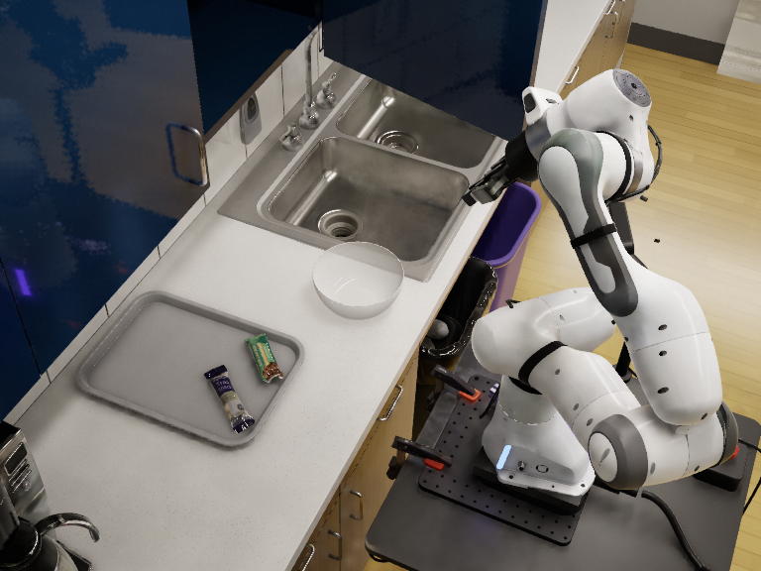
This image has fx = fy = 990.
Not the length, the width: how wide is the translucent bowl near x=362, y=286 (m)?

0.20 metres

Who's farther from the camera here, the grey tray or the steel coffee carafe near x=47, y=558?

The grey tray

